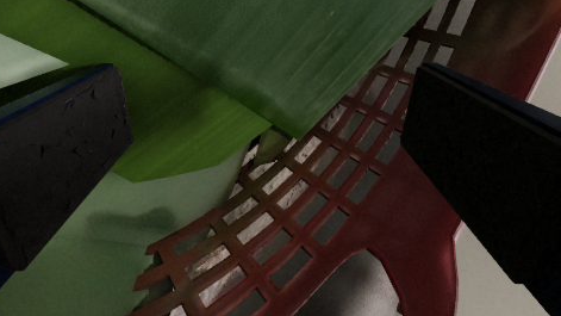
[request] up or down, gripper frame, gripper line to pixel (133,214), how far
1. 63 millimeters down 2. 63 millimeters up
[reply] 1. 63 millimeters down
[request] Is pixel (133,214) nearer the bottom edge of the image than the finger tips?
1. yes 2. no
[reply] 1. yes
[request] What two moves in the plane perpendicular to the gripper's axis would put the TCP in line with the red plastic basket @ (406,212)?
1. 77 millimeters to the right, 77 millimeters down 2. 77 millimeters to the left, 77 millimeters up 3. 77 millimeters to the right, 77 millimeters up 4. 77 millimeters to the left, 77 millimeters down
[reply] 1. 77 millimeters to the right, 77 millimeters down
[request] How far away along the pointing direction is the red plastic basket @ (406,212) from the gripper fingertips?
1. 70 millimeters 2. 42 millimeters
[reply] 2. 42 millimeters
